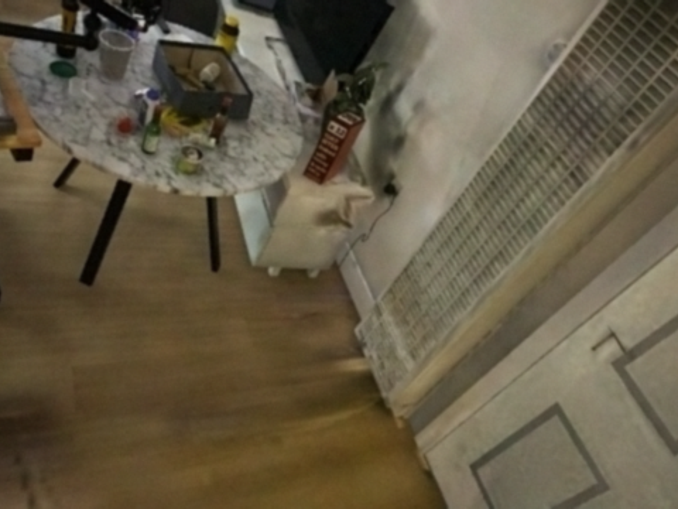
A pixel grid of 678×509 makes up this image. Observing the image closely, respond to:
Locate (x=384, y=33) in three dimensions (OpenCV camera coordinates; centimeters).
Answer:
(21.7, -104.5, 267.2)

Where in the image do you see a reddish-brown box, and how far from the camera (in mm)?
(331,163), 2270 mm

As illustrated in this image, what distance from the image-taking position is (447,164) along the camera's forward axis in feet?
7.572

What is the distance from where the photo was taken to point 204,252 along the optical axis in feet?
8.730

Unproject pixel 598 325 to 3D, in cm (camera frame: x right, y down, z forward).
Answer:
(79.4, 21.9, 173.1)

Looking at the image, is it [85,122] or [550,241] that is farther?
[85,122]

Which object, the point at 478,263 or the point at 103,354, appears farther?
the point at 103,354

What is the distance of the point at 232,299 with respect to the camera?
100.35 inches

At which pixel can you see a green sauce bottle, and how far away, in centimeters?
(149, 143), 179.6 centimeters

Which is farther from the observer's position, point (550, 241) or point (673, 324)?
point (550, 241)

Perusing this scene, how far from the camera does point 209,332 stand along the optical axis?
238.1cm

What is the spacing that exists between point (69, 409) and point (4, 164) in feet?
4.027

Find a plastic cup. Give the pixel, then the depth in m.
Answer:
(119,61), 1.953 m

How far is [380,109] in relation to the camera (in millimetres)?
2698

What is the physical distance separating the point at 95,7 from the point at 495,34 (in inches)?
56.78

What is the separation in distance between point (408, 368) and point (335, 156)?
0.888m

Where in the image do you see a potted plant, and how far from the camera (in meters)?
[342, 96], 2.266 meters

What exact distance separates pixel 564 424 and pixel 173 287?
163.2 centimetres

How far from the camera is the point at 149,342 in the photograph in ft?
7.325

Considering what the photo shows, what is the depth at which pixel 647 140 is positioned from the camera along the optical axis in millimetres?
1444

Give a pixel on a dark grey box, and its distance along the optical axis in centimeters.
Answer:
[240,89], 218.3 centimeters

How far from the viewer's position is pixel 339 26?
255.9 centimetres
